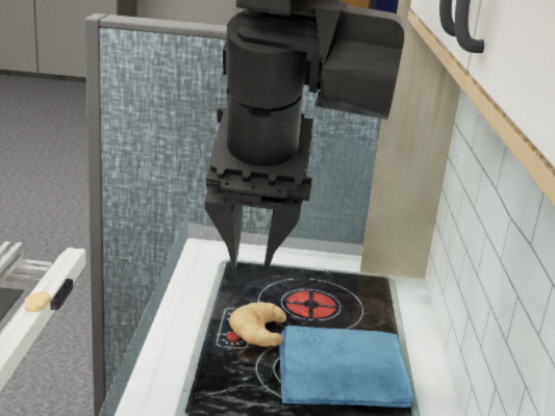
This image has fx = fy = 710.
Input: What's the camera's distance to the croissant at (252, 328)? I need it in inches.
Output: It's roughly 25.2 inches from the lens.
Input: How far is it from the croissant at (252, 328) over to the blue cloth at (369, 375)? I need it in inches.
Output: Close to 4.4 inches.
Input: Please tell me the depth of the blue cloth at (369, 375) as seen from the camera. I need it in inches.
Output: 23.8 inches.
Input: Let me know the depth of point (40, 338). I need it in inches.
Output: Roughly 67.9 inches from the viewpoint.
Input: Would you say point (36, 400) is behind point (547, 84), depth-wise, from the camera's view? (Y/N)
Output: Y.
Input: I'd like the distance from the camera to point (350, 277). I need it in inches.
Output: That's 30.8 inches.
